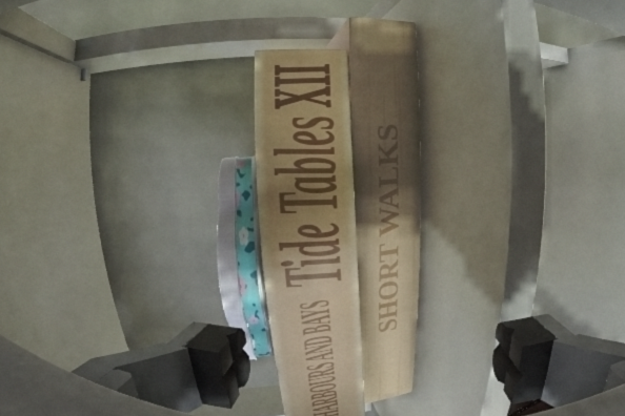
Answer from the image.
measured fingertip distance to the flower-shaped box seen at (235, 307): 7.3 cm
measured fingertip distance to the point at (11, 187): 19.0 cm
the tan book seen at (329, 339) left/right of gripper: left
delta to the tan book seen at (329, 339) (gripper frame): left: 1.8 cm, down: 2.6 cm and forward: 5.2 cm
